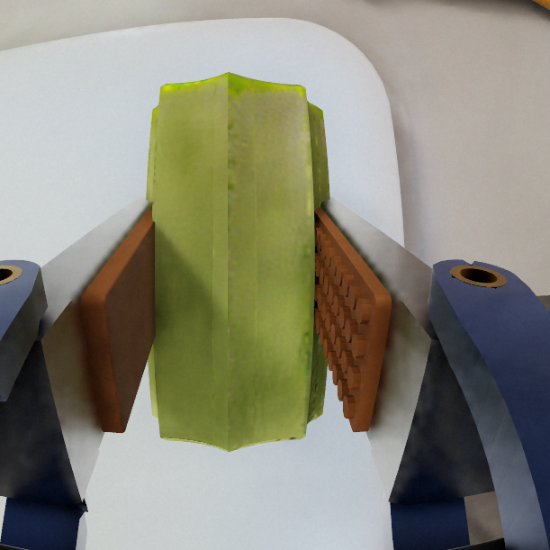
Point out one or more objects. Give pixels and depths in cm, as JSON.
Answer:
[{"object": "green gourd segment", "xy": [242, 268], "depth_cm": 7.8}]

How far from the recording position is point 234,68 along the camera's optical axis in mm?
134

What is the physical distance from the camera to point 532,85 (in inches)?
6.98

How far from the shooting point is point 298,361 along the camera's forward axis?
84 mm

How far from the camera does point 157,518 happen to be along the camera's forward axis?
13.4 centimetres

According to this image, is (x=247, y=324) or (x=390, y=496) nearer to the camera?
(x=390, y=496)

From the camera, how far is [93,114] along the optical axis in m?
0.130

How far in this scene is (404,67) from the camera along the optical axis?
17.1cm

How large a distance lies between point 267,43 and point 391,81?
0.062 meters

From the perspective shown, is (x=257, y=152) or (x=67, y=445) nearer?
(x=67, y=445)

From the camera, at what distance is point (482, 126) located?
175 mm

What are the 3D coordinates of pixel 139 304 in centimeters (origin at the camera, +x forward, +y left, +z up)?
(6.6, 2.0, -0.5)

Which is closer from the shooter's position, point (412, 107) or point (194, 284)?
point (194, 284)

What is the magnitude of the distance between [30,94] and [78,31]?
5.2 centimetres

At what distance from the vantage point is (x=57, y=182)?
13.0cm

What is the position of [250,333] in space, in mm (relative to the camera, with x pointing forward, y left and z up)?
(79, 4, -10)

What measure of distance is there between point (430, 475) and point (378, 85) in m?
0.129

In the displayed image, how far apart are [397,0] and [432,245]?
10.9 centimetres
